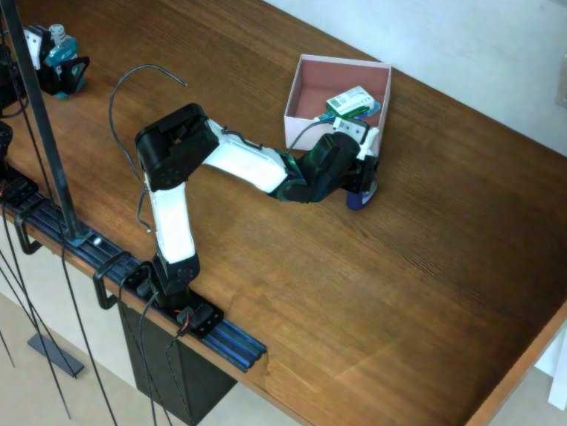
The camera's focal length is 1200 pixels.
### Can you tell me whether point (527, 158) or point (408, 376) is closer to the camera? Tell me briefly.
It looks like point (408, 376) is nearer.

### distance from camera to point (417, 389)? Tell me briefly.
The camera is 2.08 meters from point (417, 389).

### the camera and point (317, 284) less than 1 meter apart?
No

### From this vantage point, how far off is point (244, 39)? Tell me briefly.
It's roughly 2.69 meters from the lens.

### Find the distance between point (191, 354) and the camera. Tell me briefly.
2.69 meters from the camera.

### Find the distance between point (6, 151) and the camera. Tell me briefly.
I'd say 2.35 meters.

